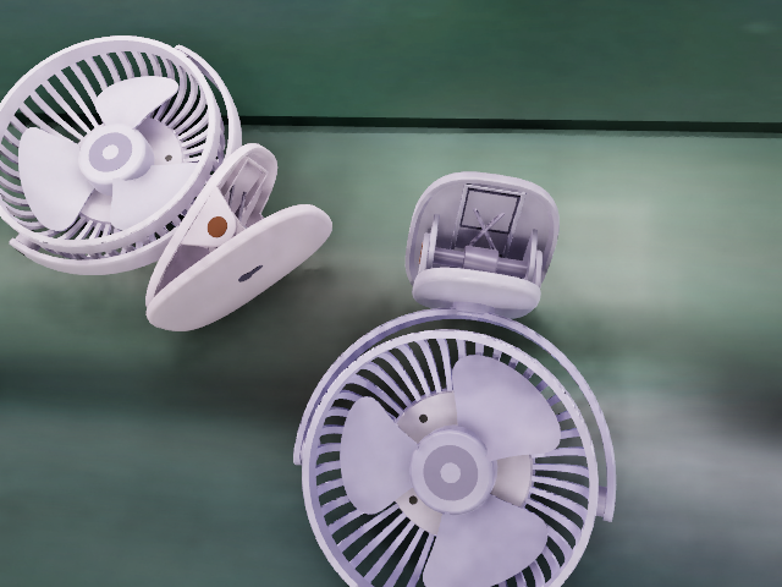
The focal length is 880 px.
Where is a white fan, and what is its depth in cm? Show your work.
Pixel: (506, 234)
Opposite edges: (321, 379), (585, 379)
Size in the image = 585 − 321 = 264 px
Real size ≈ 12.7 cm
Distance from the camera = focal length × real size / size in the image = 880 × 12.7 / 264 = 42.3 cm
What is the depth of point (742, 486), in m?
0.450
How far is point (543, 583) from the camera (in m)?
0.411
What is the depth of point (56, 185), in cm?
52.1
